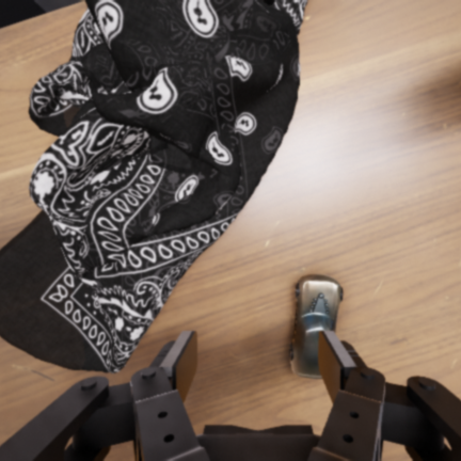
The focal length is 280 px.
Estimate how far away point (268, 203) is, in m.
0.226
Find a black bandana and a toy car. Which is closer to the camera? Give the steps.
Black bandana: pixel (117, 248), depth ≈ 17.5 cm
Toy car: pixel (320, 288), depth ≈ 21.5 cm
Comparison: 17.5 < 21.5
Closer: black bandana
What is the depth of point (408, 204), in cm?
22.4
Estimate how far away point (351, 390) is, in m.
0.095
